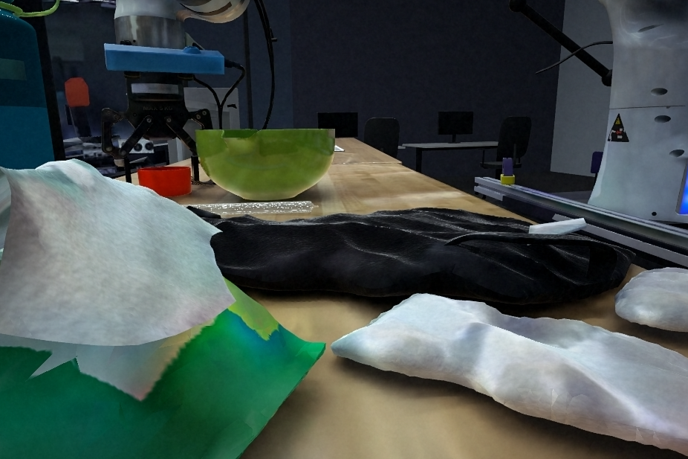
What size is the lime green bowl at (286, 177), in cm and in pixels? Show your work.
Real size ≈ 16.4 cm
Opposite edges: (200, 165), (331, 164)
Size in the image = sqrt((331 - 200)^2 + (165 - 164)^2) = 131 px
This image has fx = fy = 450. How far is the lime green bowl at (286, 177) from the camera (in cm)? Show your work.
Depth = focal length * real size / size in the image = 450 * 16.4 / 131 = 56.3 cm
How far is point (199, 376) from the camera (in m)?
0.12
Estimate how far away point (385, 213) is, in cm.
40.0
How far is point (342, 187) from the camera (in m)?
0.70
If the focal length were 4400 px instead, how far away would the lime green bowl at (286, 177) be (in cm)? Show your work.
Depth = focal length * real size / size in the image = 4400 * 16.4 / 131 = 550.8 cm
